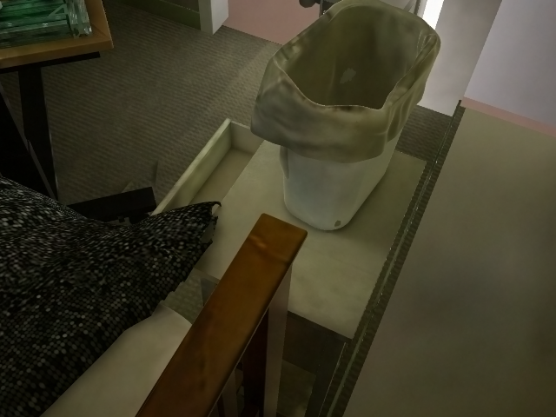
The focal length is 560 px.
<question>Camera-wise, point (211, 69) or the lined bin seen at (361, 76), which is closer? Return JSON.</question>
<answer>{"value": "lined bin seen at (361, 76)"}</answer>
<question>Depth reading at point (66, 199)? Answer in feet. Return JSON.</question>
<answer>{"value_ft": 5.9}</answer>
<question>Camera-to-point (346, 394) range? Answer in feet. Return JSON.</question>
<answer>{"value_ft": 4.8}</answer>
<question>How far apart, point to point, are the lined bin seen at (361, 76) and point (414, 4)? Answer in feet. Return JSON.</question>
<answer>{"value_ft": 2.8}</answer>
